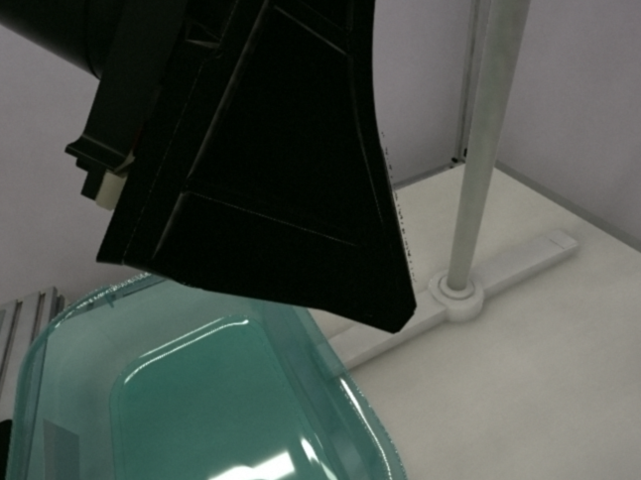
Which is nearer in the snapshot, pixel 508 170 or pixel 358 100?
pixel 358 100

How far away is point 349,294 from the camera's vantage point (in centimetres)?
11.1

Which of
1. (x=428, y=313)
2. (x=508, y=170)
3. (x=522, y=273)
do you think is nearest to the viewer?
(x=428, y=313)

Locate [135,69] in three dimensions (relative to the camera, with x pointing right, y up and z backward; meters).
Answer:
(-0.039, 0.036, -0.082)

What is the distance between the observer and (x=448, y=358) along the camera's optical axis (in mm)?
394

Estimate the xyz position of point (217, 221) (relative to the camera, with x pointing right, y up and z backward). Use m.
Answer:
(-0.026, 0.005, -0.098)

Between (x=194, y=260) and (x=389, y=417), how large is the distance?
326 millimetres

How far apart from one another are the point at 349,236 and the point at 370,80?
1.57 inches

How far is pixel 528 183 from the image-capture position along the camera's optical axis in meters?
0.615

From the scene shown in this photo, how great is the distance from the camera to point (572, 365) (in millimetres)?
370

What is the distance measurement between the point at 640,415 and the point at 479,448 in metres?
0.147

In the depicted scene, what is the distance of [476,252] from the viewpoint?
50.3cm

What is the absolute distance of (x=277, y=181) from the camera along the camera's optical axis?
0.094 meters

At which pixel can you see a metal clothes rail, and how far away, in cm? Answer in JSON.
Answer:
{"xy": [465, 283], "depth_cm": 41.2}

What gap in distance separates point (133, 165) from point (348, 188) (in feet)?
0.159

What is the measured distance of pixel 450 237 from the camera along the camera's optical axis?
531 mm

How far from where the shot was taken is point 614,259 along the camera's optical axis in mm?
462

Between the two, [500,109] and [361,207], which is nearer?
[361,207]
